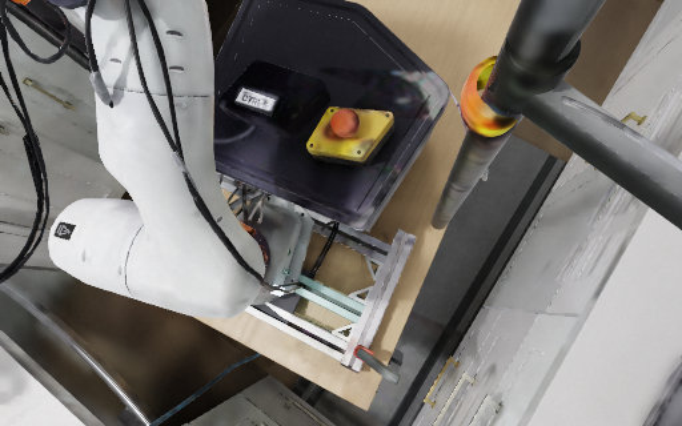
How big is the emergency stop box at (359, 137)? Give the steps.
Real span ~ 11.7 cm
Endpoints: (313, 133), (387, 140)
Apparent span = sqrt((387 - 313)**2 + (140 - 133)**2) = 74 px
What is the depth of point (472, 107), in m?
0.266
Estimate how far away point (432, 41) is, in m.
0.868
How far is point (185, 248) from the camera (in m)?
0.404
